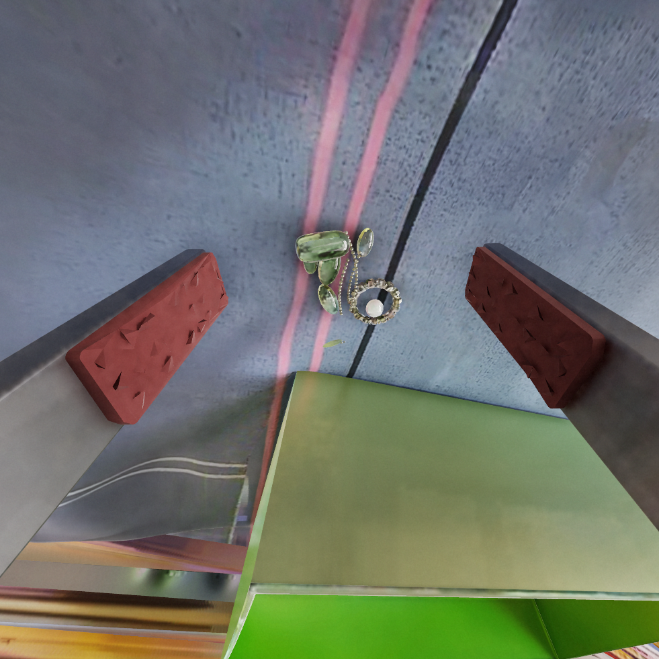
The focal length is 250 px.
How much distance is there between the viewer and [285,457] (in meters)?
0.10

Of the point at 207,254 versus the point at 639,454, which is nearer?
the point at 639,454

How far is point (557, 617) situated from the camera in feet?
0.78

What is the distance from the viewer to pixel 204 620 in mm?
245

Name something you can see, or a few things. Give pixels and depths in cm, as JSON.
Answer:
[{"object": "green stone jewellery", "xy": [318, 249], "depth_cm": 8.0}, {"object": "yellow book", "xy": [115, 655], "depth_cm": 24.7}]

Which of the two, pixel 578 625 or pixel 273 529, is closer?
pixel 273 529

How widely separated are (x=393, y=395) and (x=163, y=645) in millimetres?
282

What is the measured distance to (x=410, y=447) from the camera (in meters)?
0.12

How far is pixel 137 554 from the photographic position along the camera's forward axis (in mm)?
278

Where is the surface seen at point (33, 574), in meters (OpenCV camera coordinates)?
(-0.244, 0.197, 0.291)

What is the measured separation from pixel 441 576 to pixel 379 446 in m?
0.04

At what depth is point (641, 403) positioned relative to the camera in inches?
1.14

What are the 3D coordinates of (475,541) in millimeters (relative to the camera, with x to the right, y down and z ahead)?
(55, 72, 96)

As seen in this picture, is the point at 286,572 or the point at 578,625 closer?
the point at 286,572

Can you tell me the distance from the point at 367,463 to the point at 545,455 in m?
0.10

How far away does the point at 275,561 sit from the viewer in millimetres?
85

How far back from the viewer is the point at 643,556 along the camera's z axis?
10.2 centimetres

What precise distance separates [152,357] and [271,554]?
6.8 centimetres
